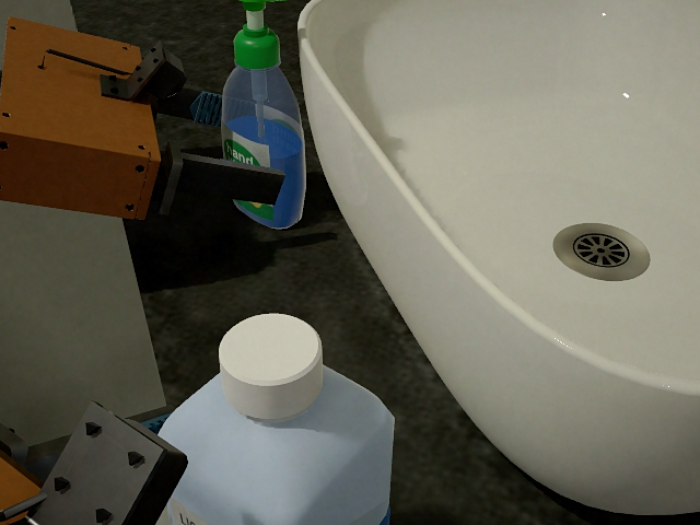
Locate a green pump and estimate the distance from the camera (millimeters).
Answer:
[252,38], 526 millimeters

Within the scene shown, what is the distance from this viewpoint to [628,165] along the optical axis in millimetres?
636

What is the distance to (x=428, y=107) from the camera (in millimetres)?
667

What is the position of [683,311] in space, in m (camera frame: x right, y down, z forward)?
(0.202, 0.030, 0.507)

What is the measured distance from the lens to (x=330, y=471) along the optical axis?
0.897 feet

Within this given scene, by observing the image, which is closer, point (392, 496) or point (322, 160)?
point (392, 496)

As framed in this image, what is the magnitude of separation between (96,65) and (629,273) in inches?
14.26

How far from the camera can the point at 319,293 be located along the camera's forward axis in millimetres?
544

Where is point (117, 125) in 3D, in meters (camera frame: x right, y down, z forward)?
(-0.136, -0.081, 0.494)

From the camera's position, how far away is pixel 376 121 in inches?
25.44

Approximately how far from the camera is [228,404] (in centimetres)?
27.8

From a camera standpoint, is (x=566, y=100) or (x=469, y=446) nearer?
(x=469, y=446)

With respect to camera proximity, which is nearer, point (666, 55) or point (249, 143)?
point (249, 143)

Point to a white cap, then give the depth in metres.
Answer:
(275, 361), 0.265 metres

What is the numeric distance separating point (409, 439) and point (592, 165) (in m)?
0.294

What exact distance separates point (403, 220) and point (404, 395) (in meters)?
0.116

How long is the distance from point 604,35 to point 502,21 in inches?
3.48

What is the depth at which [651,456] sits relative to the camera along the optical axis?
331mm

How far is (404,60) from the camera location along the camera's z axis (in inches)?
25.97
